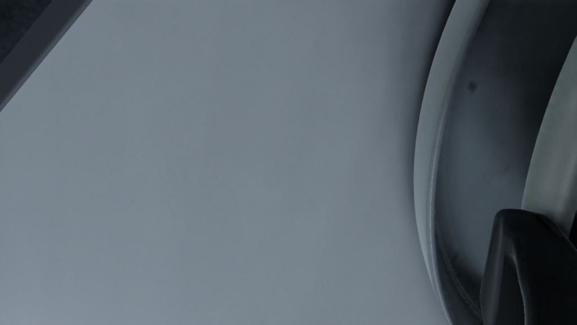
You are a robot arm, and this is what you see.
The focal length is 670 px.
how far away is the spot at (262,33) from the camera in this shot
Answer: 137 mm, roughly.
Let me know the depth of the spot at (303,216).
Answer: 160 mm, roughly.
Next, the distance between the spot at (307,9) and the spot at (214,224).
Answer: They're about 52 mm apart.
Estimate the camera's range to the spot at (214,224).
Answer: It's 151 mm away.
In this photo, does the spot at (25,188) lie less than 63 mm from the point the shot was taken from?
Answer: No.
Of the spot at (528,53) and the spot at (241,35), which sits deeper in the scene?
Answer: I'd go with the spot at (528,53).
